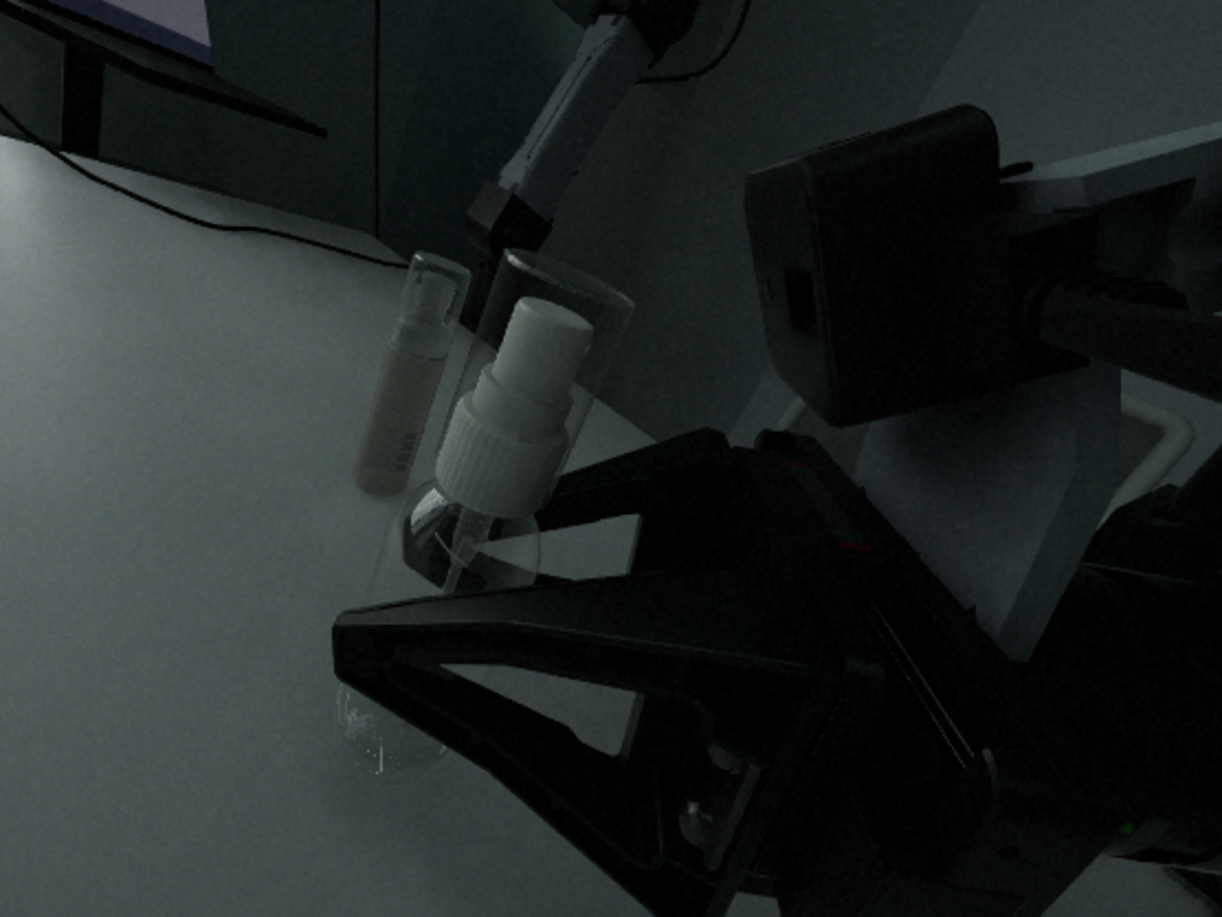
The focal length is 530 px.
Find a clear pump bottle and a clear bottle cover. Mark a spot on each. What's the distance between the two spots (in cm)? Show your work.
Clear pump bottle: at (436, 535), depth ≈ 9.5 cm
Clear bottle cover: at (482, 447), depth ≈ 8.7 cm
Difference across the image ≈ 1.9 cm
Depth difference = 9.5 - 8.7 = 0.8 cm
Total distance = √(difference across the image² + depth difference²) = √(1.9² + 0.8²) = 2.1 cm
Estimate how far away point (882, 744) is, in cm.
8.7
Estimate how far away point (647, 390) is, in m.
1.984
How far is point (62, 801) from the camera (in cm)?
13.2
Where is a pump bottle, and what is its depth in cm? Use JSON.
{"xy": [385, 454], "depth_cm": 27.5}
